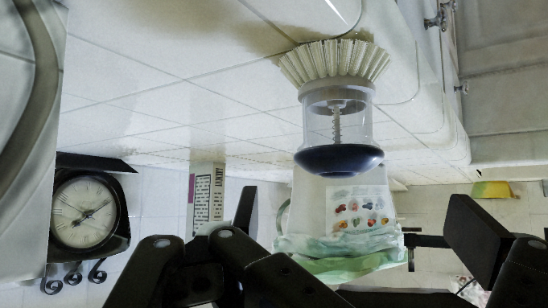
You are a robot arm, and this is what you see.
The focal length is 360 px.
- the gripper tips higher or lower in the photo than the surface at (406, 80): Lower
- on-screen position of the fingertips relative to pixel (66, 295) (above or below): Above
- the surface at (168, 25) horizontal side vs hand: Left
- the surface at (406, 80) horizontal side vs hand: Right
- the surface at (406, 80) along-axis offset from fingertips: 15.5 cm
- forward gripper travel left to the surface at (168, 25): 5.6 cm
